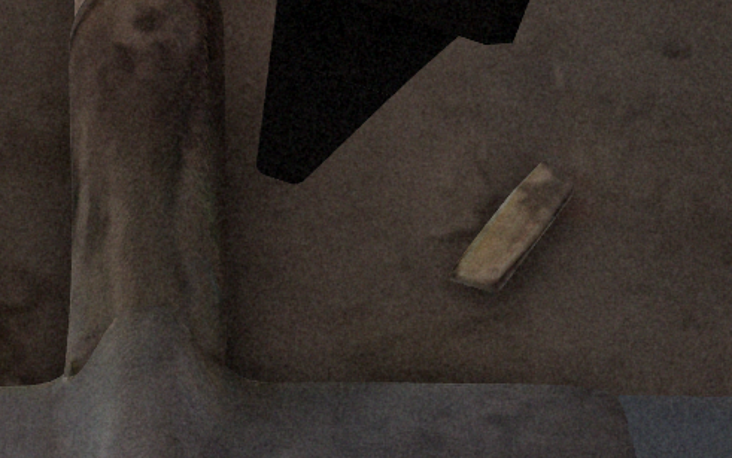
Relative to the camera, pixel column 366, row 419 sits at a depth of 67.9 cm.
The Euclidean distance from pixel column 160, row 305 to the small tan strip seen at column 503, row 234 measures 11.6 cm.
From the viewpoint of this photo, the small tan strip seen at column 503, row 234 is 75.8 cm away.
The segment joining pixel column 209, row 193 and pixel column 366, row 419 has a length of 8.0 cm.
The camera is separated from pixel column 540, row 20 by 84.1 cm.
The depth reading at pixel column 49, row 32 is 81.7 cm.
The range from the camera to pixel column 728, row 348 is 73.6 cm.
